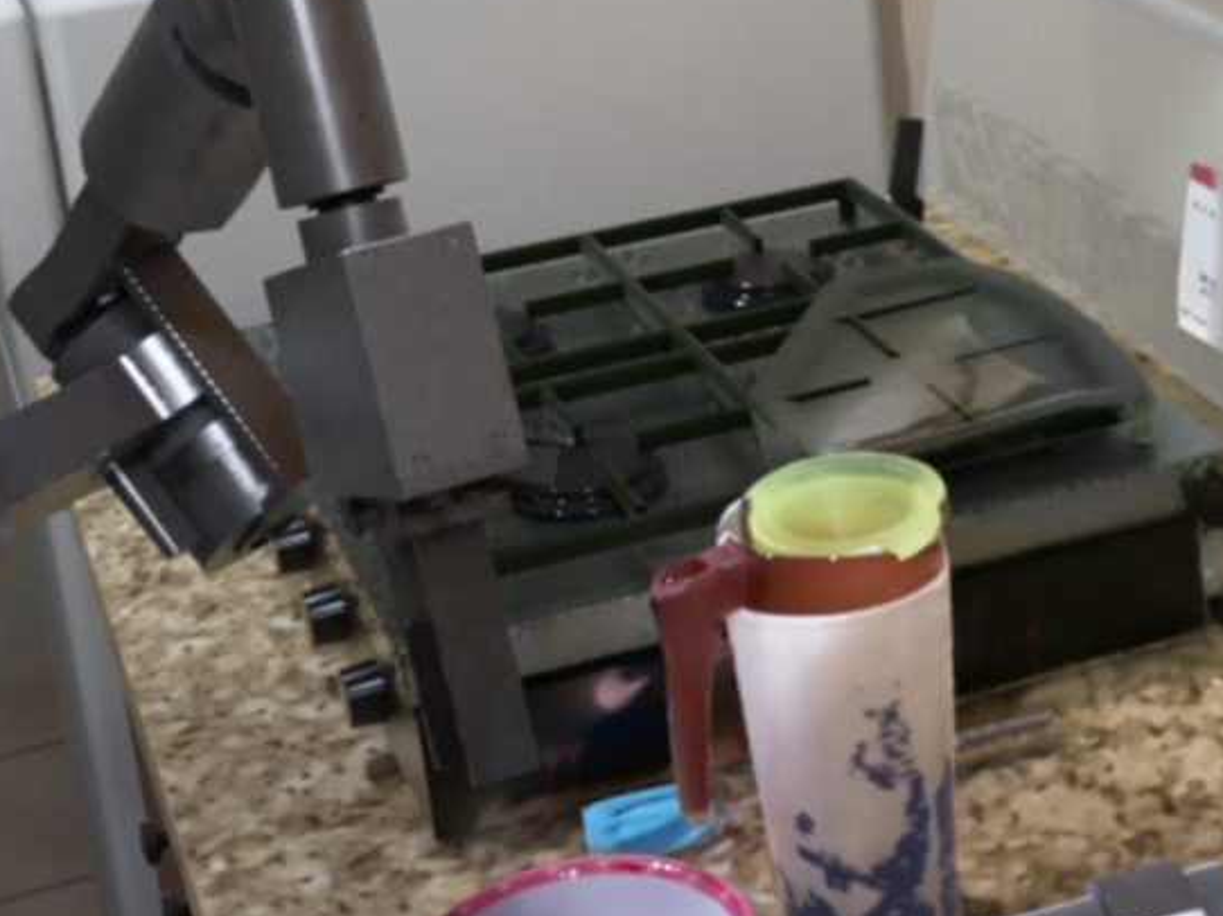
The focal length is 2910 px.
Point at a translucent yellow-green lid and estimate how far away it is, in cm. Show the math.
Position in the image: (790, 511)
Opposite edges: (740, 502), (949, 506)
Apparent span = sqrt((949 - 740)**2 + (506 - 502)**2) = 209 px
Physical span ~ 9.0 cm
Depth = focal length * physical span / apparent span = 2910 * 9.0 / 209 = 125.3 cm
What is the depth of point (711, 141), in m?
2.28
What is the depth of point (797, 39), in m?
2.29
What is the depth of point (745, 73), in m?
2.28
